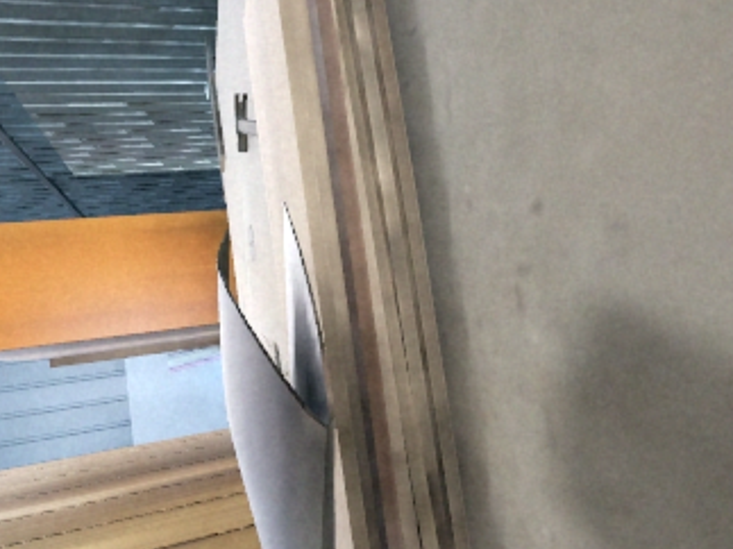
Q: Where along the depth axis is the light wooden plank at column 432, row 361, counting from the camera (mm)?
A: 281 mm.
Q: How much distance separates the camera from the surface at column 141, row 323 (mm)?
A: 1560 mm.
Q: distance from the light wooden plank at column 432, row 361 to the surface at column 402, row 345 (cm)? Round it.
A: 2 cm.
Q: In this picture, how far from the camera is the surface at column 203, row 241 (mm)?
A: 1706 mm.
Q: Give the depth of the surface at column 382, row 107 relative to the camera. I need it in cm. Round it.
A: 31 cm.
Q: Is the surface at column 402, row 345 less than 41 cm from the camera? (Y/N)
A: Y.
